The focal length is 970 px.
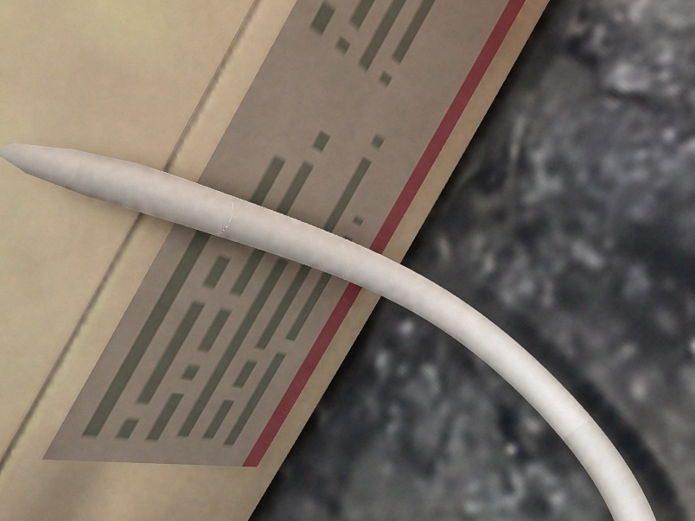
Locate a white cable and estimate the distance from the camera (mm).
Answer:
[69,168], 178 mm

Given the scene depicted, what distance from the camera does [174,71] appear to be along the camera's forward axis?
7.42 inches

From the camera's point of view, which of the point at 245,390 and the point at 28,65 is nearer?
the point at 28,65

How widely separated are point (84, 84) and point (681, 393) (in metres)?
0.176

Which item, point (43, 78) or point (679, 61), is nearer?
point (43, 78)

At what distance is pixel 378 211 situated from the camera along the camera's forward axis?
0.268 metres

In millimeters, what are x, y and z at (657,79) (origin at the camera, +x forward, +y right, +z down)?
(283, 90, -53)

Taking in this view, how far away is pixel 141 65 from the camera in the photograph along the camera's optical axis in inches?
7.15

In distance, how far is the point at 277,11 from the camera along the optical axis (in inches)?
7.96

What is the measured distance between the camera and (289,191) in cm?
23.3

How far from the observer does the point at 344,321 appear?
288 millimetres

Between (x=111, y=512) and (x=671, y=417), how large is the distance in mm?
150

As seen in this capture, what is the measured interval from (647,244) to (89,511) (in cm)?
16.6

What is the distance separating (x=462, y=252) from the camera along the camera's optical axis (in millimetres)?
301

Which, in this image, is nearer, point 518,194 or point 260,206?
point 260,206

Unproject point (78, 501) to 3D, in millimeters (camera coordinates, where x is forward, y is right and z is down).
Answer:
(231, -65, 58)

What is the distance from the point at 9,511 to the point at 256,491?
0.098 meters

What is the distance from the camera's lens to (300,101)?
8.69 inches
